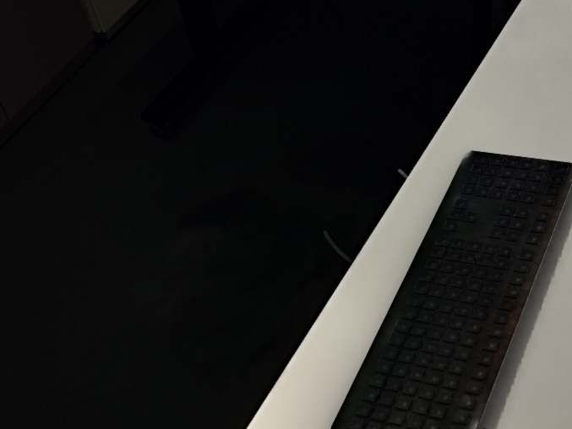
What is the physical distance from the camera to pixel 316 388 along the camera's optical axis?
1.098m

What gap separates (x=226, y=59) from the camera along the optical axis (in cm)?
282.8

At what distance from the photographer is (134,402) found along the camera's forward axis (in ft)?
6.927

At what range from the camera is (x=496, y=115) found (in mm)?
1333

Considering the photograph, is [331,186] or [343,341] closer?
[343,341]

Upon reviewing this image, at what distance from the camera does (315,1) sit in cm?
294.7

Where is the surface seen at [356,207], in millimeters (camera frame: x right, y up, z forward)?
(175, 18, 2374)

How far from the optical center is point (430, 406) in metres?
1.036

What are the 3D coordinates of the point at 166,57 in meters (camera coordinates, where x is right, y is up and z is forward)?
(-0.362, 0.476, 2.877)

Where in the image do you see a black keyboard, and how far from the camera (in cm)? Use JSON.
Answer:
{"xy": [427, 357], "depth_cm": 107.4}

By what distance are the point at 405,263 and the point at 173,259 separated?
1.242 m

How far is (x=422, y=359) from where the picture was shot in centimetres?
107.5

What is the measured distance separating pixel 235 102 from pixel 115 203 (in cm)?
46.0

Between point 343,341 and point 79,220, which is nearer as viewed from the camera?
point 343,341

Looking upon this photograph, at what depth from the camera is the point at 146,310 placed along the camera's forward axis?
2.269 m

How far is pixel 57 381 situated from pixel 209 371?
35.1 cm

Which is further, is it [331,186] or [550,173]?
[331,186]

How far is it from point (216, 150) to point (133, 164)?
0.753 feet
